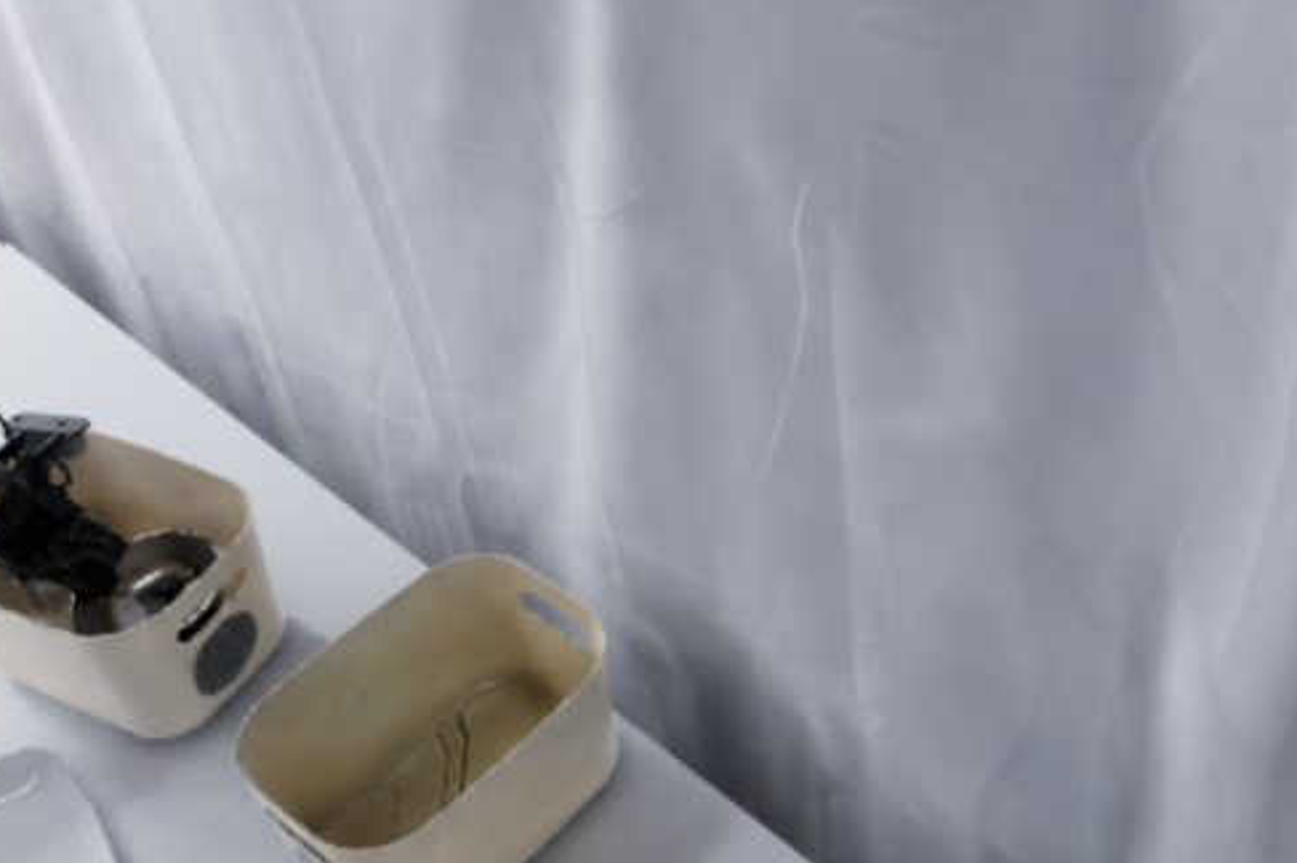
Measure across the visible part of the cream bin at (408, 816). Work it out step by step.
True span ≈ 21.4 cm
Edge pixels: (346, 631), (542, 844)
Span in the image = sqrt((542 - 346)^2 + (844 - 631)^2) = 289 px
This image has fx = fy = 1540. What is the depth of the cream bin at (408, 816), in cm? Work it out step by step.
Distance from the camera = focal length * true span / span in the image = 1540 * 21.4 / 289 = 114.0 cm
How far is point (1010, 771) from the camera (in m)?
1.030
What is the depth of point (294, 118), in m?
1.234
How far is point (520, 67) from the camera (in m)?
0.986
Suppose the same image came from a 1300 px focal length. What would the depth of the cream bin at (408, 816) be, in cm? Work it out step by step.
Distance from the camera = focal length * true span / span in the image = 1300 * 21.4 / 289 = 96.3 cm
